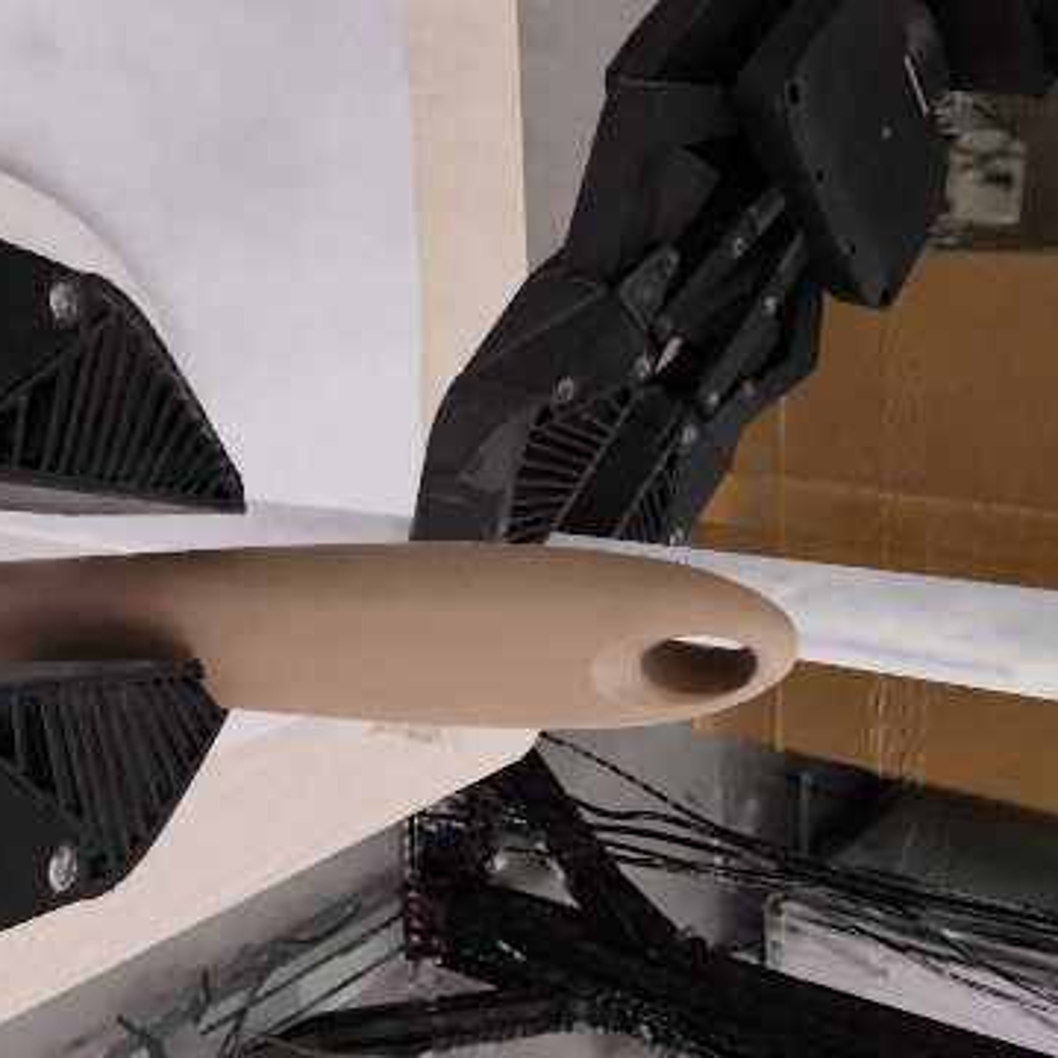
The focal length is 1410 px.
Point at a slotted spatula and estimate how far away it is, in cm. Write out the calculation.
Position in the image: (242, 621)
Edges: (251, 546), (251, 710)
Span in pixels = 710 - 546 = 164 px
Real span ≈ 2.1 cm
Distance from the camera = focal length × real span / span in pixels = 1410 × 2.1 / 164 = 18.1 cm
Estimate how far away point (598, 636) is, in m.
0.167
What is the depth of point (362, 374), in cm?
60.7
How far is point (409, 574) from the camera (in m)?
0.173
